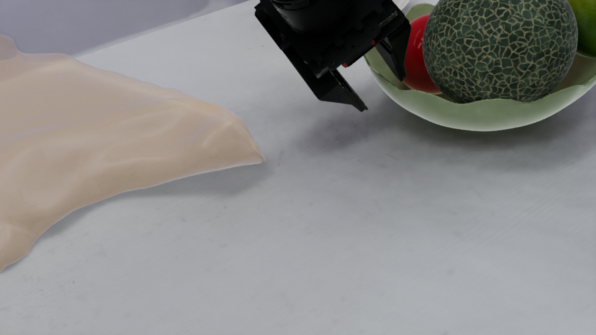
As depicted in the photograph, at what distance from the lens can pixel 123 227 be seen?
0.529 meters

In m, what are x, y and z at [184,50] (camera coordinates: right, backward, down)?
(-0.147, -0.817, -0.151)

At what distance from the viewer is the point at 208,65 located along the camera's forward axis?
773 millimetres

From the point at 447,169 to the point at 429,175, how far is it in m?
0.017

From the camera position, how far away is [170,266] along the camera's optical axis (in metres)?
0.484

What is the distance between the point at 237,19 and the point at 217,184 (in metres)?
0.391

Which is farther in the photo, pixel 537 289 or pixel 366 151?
pixel 366 151

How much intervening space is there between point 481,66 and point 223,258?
249 millimetres

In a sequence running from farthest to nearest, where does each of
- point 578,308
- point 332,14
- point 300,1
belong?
point 332,14 > point 300,1 > point 578,308

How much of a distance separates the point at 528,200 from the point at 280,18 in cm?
24.8

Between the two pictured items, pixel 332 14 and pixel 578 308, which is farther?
pixel 332 14

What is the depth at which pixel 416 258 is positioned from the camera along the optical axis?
1.519 feet

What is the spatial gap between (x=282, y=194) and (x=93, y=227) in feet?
0.533

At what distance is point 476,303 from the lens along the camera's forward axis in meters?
0.422

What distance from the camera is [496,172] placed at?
53.7cm

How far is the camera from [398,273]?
1.486 ft

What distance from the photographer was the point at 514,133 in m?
0.583

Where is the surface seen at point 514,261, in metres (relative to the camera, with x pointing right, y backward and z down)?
(0.155, -0.450, 0.067)

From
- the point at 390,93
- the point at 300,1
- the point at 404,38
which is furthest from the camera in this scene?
the point at 390,93

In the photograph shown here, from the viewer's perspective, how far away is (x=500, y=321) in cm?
40.8

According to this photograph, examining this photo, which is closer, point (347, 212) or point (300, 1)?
point (300, 1)

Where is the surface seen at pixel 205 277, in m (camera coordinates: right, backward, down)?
(-0.069, -0.470, 0.082)

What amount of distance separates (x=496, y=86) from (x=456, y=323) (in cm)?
19.1
